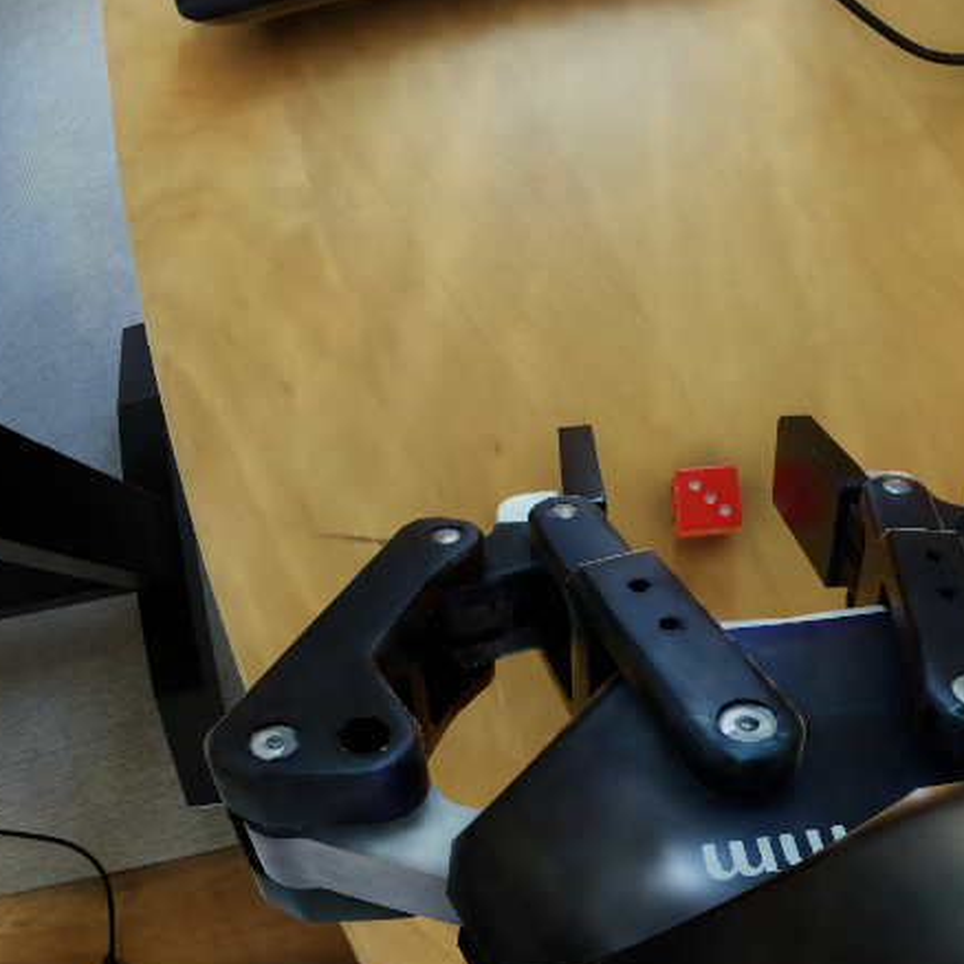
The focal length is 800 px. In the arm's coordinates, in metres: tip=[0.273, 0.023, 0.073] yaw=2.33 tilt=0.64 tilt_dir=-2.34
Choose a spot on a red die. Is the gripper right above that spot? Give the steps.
Red die: pixel (714, 487)
Where the gripper would land: (664, 494)
Error right in the picture ≈ 0.011 m
Error up in the picture ≈ -0.002 m
Picture right, in the arm's axes = (cos(yaw), sin(yaw)) = (cos(2.33), sin(2.33)) = (-0.688, 0.725)
Picture up, in the arm's axes = (-sin(yaw), cos(yaw)) = (-0.725, -0.688)
Move = error right × picture right + error up × picture up = 0.011 × (-0.688, 0.725) + (-0.002) × (-0.725, -0.688) = (-0.006, 0.009) m
Target = tip + move = (0.273, 0.023) + (-0.006, 0.009) = (0.267, 0.032) m
Distance to move = √((-0.006)² + 0.009²) = 0.011 m
Lined up (within 0.02 m)? 0.011 < 0.02, so yes
